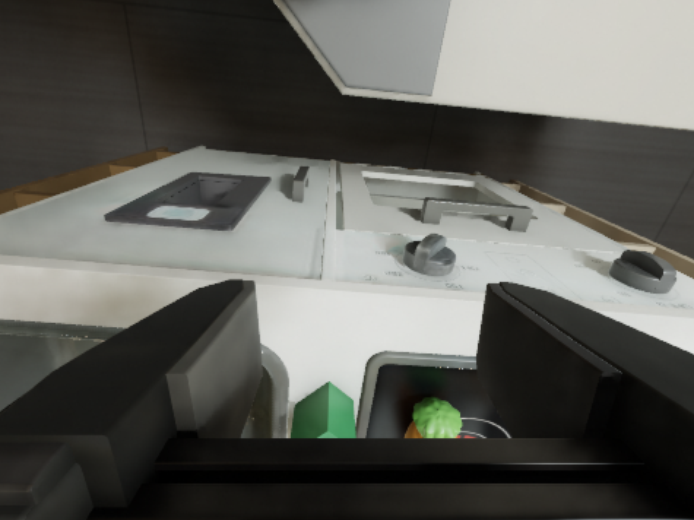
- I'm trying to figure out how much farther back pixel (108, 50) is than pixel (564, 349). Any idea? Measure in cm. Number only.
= 54.4
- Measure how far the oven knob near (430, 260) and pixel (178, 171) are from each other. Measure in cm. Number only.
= 38.6
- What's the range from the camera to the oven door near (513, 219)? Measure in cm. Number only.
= 36.1
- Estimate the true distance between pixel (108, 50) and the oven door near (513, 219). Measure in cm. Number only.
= 76.3
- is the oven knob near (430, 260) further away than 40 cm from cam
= No.
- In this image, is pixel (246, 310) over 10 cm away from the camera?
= No.
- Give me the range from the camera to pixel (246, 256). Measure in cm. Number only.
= 24.1
